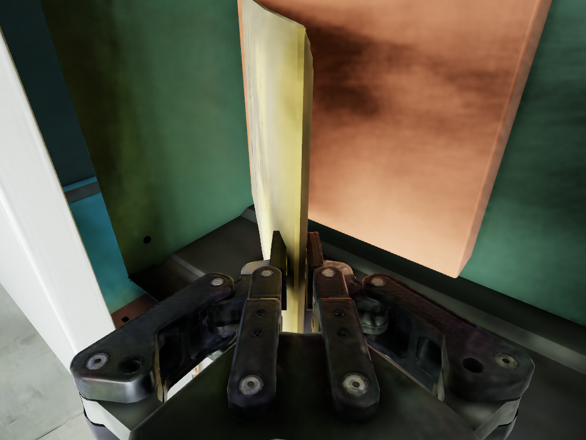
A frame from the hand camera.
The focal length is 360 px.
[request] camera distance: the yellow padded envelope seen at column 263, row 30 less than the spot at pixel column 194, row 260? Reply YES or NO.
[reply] YES
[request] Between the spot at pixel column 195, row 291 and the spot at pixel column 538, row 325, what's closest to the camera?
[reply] the spot at pixel column 195, row 291
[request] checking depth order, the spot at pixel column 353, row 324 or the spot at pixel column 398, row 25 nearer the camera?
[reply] the spot at pixel column 353, row 324
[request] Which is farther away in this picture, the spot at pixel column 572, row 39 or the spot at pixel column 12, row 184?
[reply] the spot at pixel column 572, row 39
